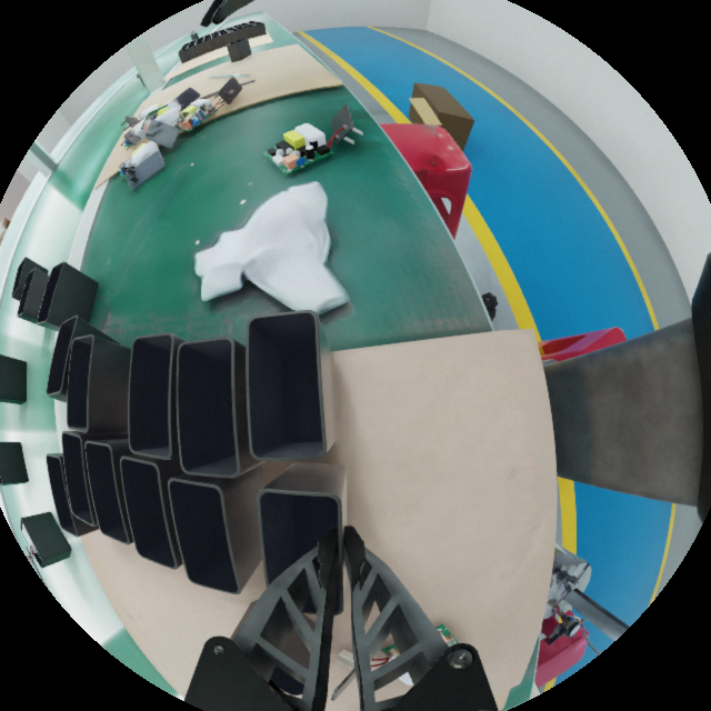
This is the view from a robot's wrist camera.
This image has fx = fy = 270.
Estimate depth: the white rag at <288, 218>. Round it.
About 0.14 m from the camera.
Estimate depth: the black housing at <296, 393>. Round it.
About 0.14 m from the camera.
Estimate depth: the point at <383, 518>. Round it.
About 0.13 m from the camera.
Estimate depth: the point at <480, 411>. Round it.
About 0.14 m from the camera.
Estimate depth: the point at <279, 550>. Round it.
About 0.09 m from the camera.
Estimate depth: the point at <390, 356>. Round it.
About 0.15 m from the camera.
